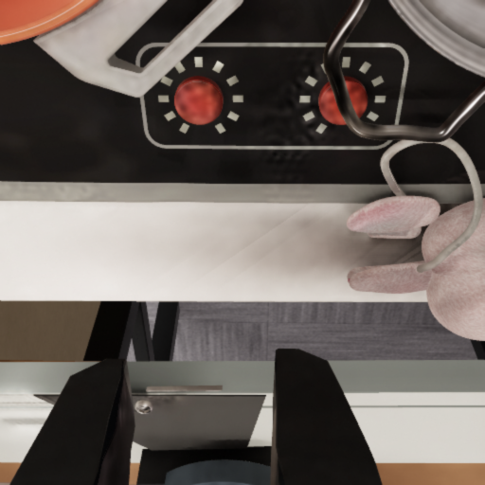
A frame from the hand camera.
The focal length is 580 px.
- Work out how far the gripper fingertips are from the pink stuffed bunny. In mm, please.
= 80
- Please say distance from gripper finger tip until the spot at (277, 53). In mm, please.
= 81
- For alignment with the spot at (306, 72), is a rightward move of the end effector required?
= Yes
